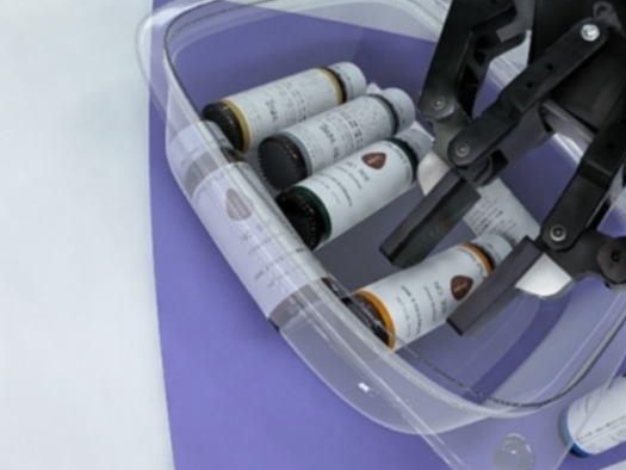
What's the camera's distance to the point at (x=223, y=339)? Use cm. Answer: Approximately 18.5 cm.
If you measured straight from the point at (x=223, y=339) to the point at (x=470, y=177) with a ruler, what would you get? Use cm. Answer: Looks like 9.7 cm.
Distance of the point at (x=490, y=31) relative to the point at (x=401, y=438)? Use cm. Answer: The distance is about 14.5 cm.
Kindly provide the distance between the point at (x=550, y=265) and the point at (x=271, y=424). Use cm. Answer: Just about 9.8 cm.
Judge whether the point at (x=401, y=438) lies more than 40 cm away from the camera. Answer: no
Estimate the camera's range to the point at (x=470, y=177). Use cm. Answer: Roughly 18.9 cm from the viewpoint.
